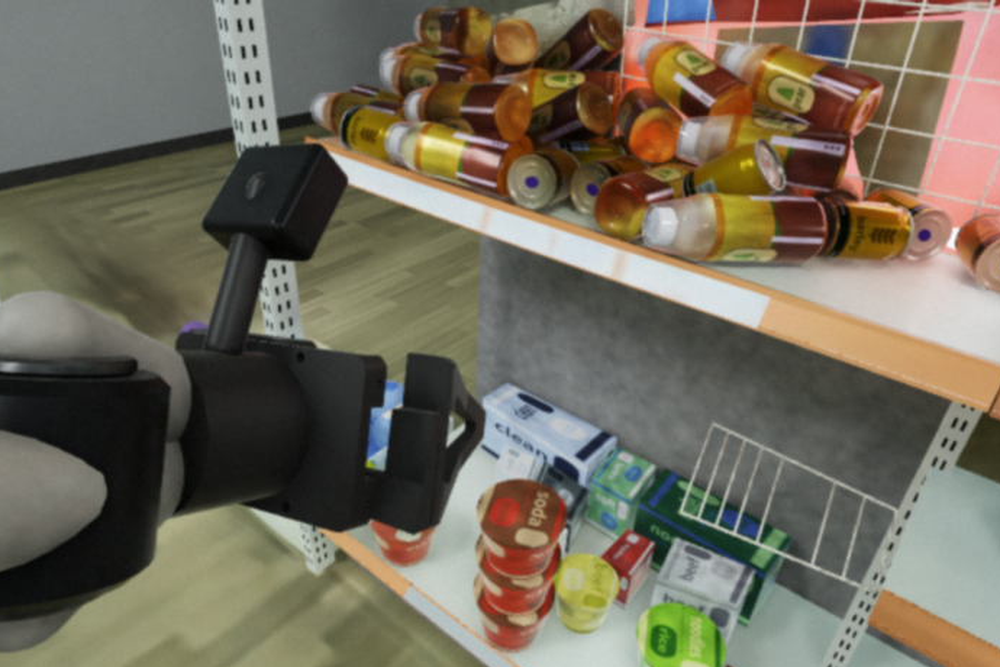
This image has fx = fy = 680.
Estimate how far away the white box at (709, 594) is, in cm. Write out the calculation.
True size ≈ 14.9 cm
Edges: (659, 574), (742, 608)
Apparent size = √((742 − 659)² + (608 − 574)²) = 90 px
Distance = focal length × true size / apparent size = 680 × 14.9 / 90 = 112.6 cm
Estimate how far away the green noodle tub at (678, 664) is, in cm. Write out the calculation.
True size ≈ 14.3 cm
Edges: (638, 649), (725, 649)
Apparent size = 725 − 638 = 87 px
Distance = focal length × true size / apparent size = 680 × 14.3 / 87 = 111.8 cm
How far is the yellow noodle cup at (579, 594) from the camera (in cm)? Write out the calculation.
True size ≈ 13.5 cm
Edges: (564, 626), (598, 558)
Apparent size = √((598 − 564)² + (626 − 558)²) = 76 px
Distance = focal length × true size / apparent size = 680 × 13.5 / 76 = 120.8 cm
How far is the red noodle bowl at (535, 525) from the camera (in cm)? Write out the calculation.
True size ≈ 15.6 cm
Edges: (496, 571), (536, 481)
Apparent size = √((536 − 496)² + (571 − 481)²) = 98 px
Distance = focal length × true size / apparent size = 680 × 15.6 / 98 = 108.2 cm
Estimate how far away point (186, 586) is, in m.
1.46
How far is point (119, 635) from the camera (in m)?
1.35
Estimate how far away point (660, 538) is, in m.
1.31
